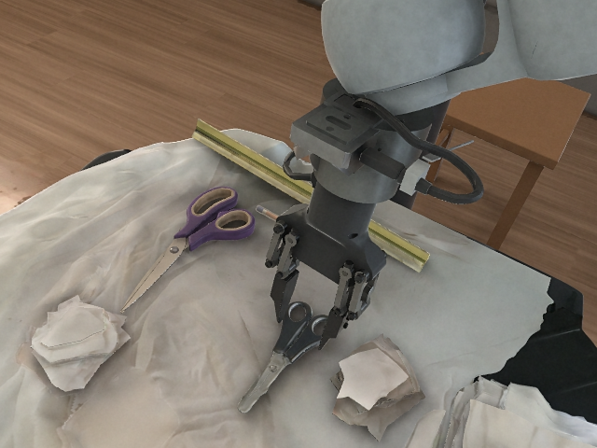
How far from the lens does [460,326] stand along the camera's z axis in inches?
22.94

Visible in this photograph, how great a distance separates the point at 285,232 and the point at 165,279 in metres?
0.18

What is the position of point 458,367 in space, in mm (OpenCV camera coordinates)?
(155, 139, 549)

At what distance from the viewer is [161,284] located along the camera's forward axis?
57.9 cm

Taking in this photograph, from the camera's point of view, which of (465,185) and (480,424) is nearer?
(480,424)

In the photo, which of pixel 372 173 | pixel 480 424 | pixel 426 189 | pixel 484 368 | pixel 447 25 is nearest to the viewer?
pixel 447 25

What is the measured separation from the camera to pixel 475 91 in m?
1.42

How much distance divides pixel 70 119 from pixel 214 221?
4.796ft

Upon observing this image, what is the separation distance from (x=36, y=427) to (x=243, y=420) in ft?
0.55

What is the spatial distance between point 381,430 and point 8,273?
382mm

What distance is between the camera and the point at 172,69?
2151 mm

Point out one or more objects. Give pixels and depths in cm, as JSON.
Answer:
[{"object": "purple handled scissors", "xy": [197, 227], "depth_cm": 62.1}, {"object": "yellow triangular ruler", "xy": [248, 156], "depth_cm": 68.5}, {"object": "small black handled scissors", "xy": [298, 350], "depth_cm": 53.3}]

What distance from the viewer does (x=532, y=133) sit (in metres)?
1.32

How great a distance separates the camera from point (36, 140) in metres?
1.79

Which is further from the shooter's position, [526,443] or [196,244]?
[196,244]

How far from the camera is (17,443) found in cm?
45.0

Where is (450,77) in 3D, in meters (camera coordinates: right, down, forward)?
(0.085, -0.082, 0.318)

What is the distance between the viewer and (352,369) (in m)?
0.51
